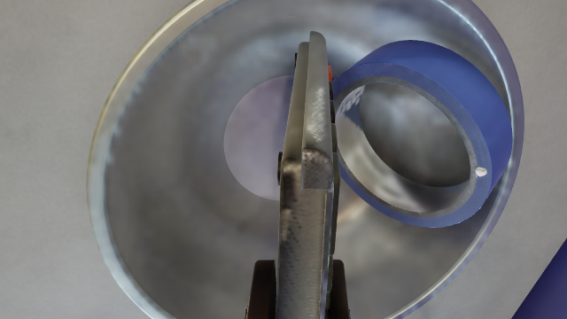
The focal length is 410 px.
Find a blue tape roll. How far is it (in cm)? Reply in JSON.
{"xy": [474, 120], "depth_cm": 16.5}
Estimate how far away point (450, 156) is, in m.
0.23
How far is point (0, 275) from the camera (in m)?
0.24
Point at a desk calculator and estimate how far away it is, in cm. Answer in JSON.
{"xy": [309, 169], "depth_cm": 8.3}
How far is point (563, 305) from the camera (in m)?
0.38
